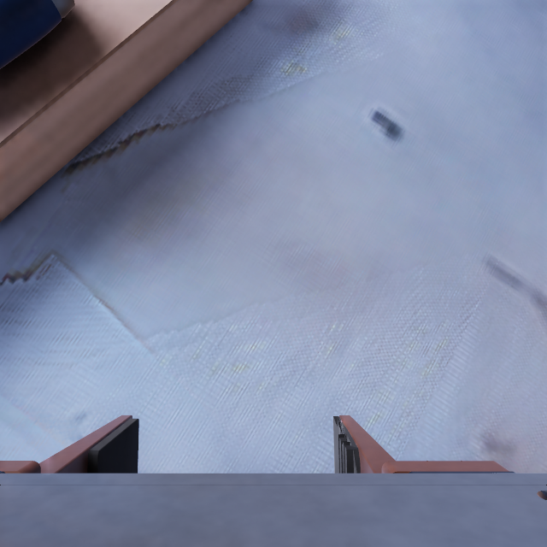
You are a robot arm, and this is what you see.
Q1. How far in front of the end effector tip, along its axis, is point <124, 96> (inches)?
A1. ~1.4 in

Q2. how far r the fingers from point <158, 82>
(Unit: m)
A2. ~0.188 m

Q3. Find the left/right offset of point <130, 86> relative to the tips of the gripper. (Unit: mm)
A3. 56 mm to the left

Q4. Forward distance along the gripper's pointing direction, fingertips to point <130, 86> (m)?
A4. ~0.034 m

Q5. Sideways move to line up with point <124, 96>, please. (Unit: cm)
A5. 6.0 cm to the left

